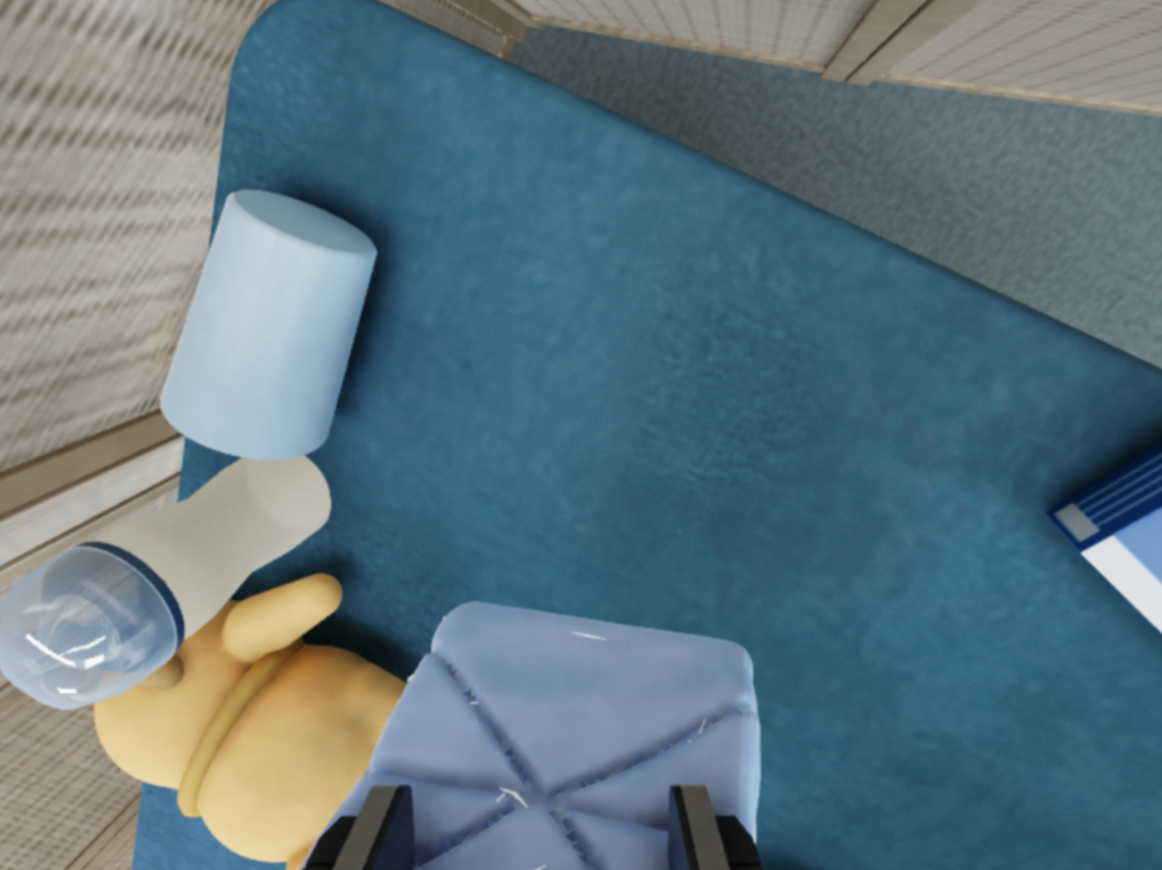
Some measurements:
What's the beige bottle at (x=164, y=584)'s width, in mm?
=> 54mm
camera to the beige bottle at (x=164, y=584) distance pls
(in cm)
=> 24.1cm
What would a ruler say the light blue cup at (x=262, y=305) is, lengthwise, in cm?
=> 11.1cm
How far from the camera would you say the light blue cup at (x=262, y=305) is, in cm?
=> 23.6cm
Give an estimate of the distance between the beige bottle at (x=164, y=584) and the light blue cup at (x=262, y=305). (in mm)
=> 117mm
